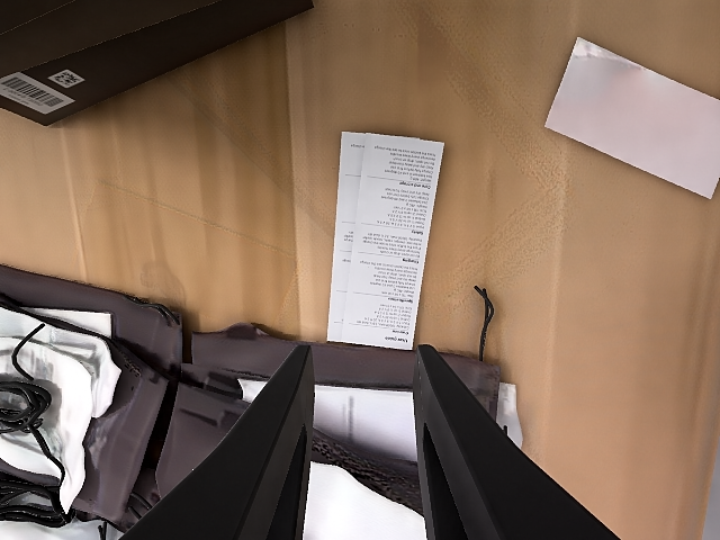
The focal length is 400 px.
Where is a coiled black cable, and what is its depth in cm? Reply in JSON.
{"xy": [39, 399], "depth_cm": 25.0}
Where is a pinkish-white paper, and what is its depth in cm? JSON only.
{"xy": [620, 91], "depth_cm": 24.0}
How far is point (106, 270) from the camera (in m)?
0.267
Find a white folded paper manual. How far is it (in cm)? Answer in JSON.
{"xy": [396, 224], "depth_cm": 25.7}
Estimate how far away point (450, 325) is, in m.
0.273
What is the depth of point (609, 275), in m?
0.266
